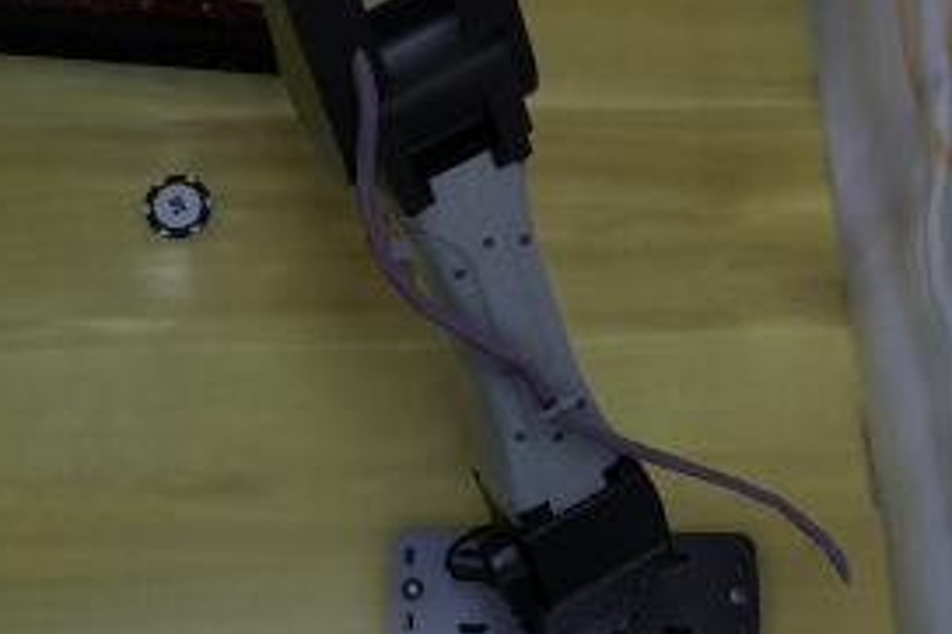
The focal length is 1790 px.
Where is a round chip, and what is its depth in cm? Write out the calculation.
Location: (190, 211)
Edge pixels: (144, 206), (213, 206)
Apparent size = 213 - 144 = 69 px
Physical size ≈ 4.1 cm
Distance = focal length · physical size / apparent size = 1790 · 4.1 / 69 = 106.4 cm
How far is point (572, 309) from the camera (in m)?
1.044
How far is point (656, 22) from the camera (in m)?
1.112
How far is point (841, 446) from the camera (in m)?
1.016
